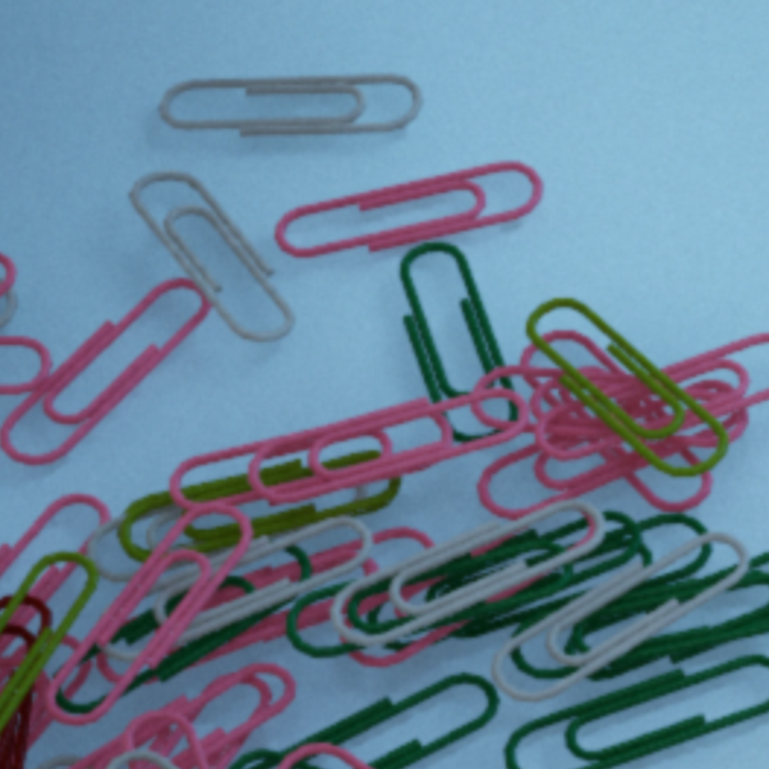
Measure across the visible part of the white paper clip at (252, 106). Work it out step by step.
Real size ≈ 2.8 cm
Edges: (160, 110), (423, 101)
Size in pixels = √((423 − 160)² + (110 − 101)²) = 263 px
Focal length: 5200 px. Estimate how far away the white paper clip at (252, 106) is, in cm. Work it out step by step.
Depth = focal length × real size ÷ size in pixels = 5200 × 2.8 ÷ 263 = 55.4 cm
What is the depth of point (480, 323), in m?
0.533
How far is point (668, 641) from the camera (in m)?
0.501
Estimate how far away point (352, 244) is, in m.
0.541
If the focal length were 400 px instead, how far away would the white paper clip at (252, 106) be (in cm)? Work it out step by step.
Depth = focal length × real size ÷ size in pixels = 400 × 2.8 ÷ 263 = 4.3 cm
